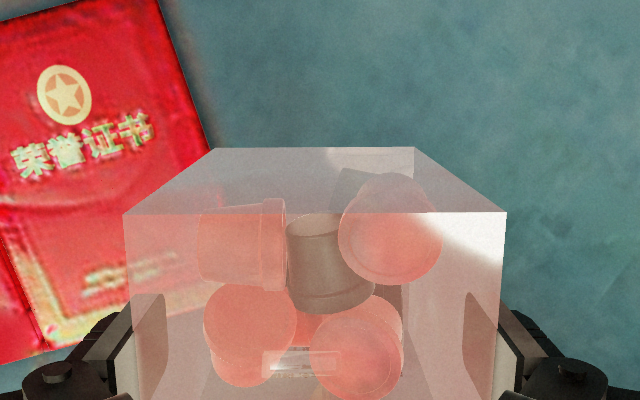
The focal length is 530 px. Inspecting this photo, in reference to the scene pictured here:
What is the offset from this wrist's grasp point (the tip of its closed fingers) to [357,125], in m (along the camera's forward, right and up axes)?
(0.210, 0.027, 0.084)

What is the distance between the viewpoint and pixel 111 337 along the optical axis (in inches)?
4.58

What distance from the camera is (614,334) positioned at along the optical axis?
40.5 centimetres

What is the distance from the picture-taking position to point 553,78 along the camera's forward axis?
359mm

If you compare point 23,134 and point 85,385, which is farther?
point 23,134

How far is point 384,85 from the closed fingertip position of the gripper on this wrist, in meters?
0.236

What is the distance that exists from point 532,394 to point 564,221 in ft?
1.051

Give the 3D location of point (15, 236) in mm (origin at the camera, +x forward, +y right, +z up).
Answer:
(361, -207, -25)

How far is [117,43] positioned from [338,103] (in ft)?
0.478

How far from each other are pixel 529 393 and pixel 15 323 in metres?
0.381

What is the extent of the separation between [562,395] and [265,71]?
293mm

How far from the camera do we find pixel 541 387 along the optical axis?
0.314ft

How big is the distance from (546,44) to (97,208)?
12.59 inches

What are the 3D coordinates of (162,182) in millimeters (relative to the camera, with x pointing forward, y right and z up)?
(357, -106, 12)

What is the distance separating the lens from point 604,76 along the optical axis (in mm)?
360

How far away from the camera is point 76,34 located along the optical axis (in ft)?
1.093

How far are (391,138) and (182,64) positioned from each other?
0.482ft

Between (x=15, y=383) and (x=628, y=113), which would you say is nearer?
(x=628, y=113)

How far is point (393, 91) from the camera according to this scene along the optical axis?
1.168 ft

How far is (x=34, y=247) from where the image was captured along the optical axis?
0.363 metres

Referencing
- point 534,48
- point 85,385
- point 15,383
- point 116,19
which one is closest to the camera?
point 85,385

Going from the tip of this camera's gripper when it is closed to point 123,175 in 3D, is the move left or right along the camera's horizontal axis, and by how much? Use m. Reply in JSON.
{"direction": "left", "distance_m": 0.130}

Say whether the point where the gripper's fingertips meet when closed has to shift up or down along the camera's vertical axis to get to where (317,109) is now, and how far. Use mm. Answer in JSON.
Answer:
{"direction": "up", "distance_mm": 94}

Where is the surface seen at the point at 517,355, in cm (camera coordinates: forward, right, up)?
(10.9, 4.0, -3.2)

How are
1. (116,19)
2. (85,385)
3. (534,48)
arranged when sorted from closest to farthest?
(85,385) < (116,19) < (534,48)

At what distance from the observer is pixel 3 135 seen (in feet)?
1.132
